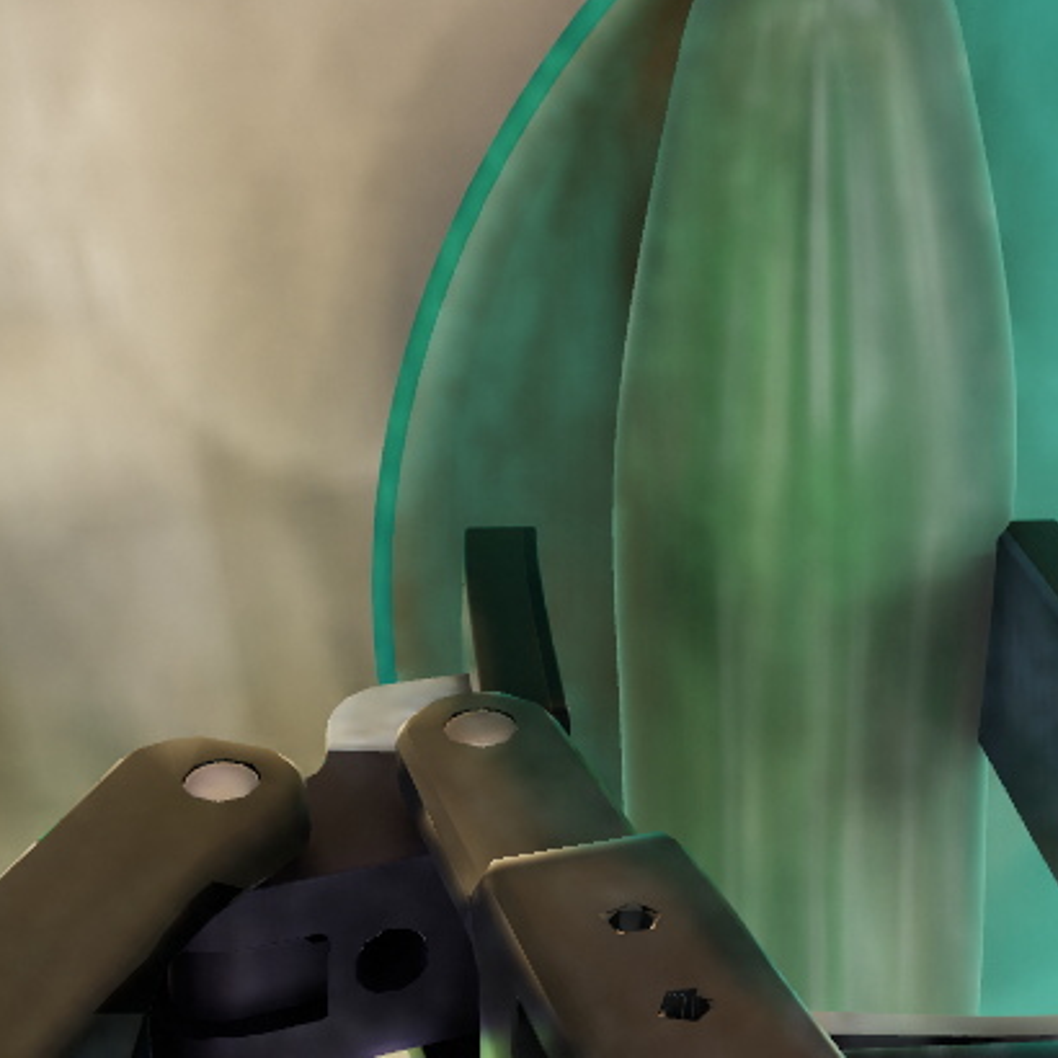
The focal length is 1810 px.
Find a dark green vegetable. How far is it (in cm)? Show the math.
Location: (803, 344)
Endpoints: (616, 439), (1016, 451)
Size in the image = sqrt((1016 - 616)^2 + (451 - 439)^2) = 400 px
True size: about 3.5 cm
Depth = focal length * true size / size in the image = 1810 * 3.5 / 400 = 15.8 cm
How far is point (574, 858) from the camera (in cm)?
10.2
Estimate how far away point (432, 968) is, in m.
0.124
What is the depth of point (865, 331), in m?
0.151
